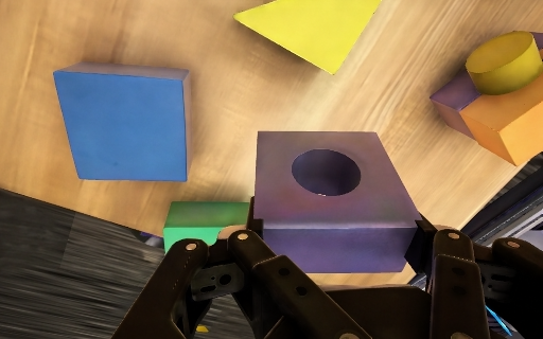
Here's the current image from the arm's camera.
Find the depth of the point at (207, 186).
around 27.0cm
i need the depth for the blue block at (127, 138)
around 20.1cm
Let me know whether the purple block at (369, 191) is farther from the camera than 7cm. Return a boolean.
true
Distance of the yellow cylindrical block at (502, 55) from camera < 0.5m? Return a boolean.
true
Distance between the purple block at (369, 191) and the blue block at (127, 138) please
around 15.7cm
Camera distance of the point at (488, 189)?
around 30.7cm
